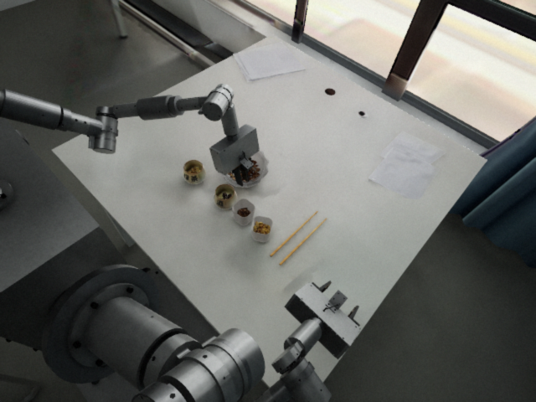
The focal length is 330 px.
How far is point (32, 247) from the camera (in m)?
0.431
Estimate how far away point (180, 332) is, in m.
0.425
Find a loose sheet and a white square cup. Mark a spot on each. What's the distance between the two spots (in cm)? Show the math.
Loose sheet: pixel (407, 181), depth ≈ 124.9 cm
White square cup: pixel (255, 235), depth ≈ 103.2 cm
Offset across the image ≈ 59.8 cm
Depth offset = 124.9 - 103.2 = 21.7 cm
Total distance = sqrt(offset across the image^2 + depth offset^2) = sqrt(59.8^2 + 21.7^2) = 63.6 cm
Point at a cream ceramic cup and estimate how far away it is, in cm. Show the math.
Location: (220, 189)
Edges: (225, 184), (225, 209)
Apparent size = 209 - 184 = 25 px
Real size ≈ 8.7 cm
Depth = focal length * real size / apparent size = 330 * 8.7 / 25 = 114.8 cm
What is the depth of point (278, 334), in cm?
91.2
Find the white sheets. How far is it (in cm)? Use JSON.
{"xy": [270, 60], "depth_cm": 161.0}
